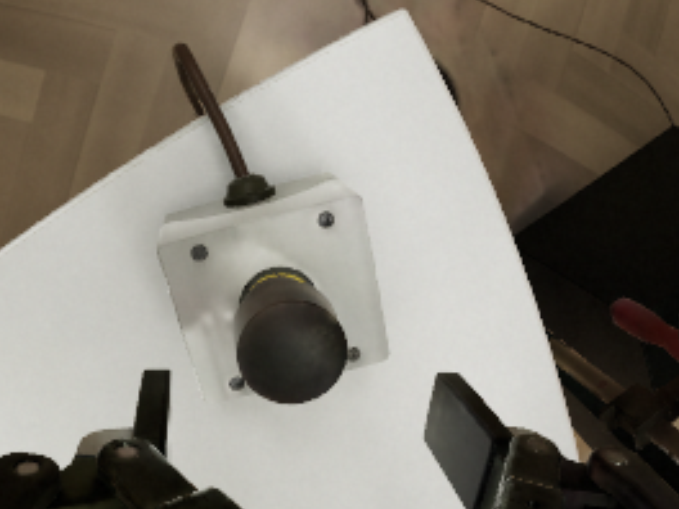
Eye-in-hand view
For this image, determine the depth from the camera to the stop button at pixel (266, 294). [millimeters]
199 mm.
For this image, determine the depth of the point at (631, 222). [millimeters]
941 mm.
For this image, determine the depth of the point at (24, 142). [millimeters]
900 mm.
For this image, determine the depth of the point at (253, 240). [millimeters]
229 mm.
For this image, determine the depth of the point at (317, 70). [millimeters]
273 mm.
